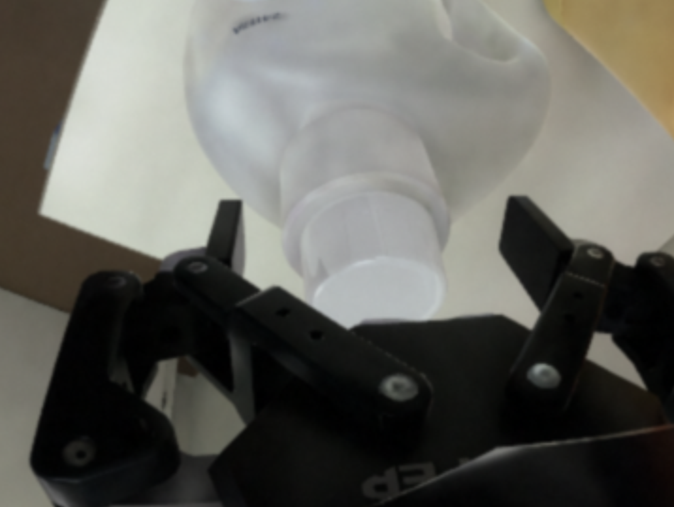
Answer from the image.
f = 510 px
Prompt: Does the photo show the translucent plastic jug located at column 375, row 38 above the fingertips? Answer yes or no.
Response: Yes

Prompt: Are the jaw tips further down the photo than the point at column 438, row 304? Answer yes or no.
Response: No

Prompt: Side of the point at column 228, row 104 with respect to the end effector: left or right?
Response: Left

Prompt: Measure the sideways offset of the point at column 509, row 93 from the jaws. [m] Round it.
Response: 0.06 metres to the right

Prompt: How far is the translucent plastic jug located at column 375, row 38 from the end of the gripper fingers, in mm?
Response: 71 millimetres

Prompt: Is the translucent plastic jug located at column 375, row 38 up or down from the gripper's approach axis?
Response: Up

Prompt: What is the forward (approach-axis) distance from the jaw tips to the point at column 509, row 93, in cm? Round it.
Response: 4 centimetres

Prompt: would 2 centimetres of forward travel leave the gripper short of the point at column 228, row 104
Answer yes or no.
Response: Yes

